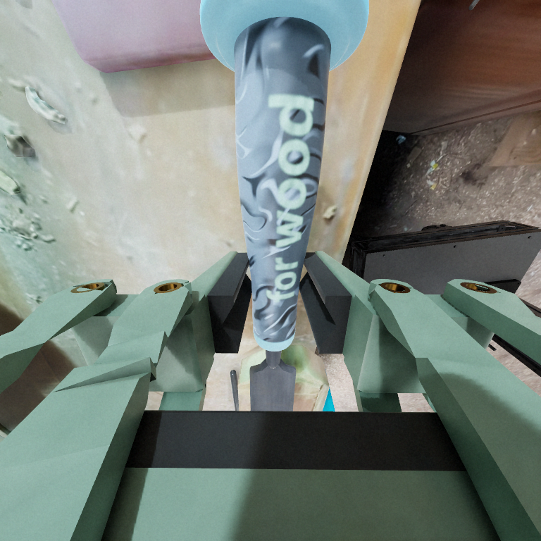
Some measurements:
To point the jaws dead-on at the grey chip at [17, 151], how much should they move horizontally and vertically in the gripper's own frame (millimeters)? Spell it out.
One hundred fifty-seven millimetres left, sixty-five millimetres up
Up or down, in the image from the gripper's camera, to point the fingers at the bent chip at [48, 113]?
Up
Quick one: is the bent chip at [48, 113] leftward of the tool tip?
Yep
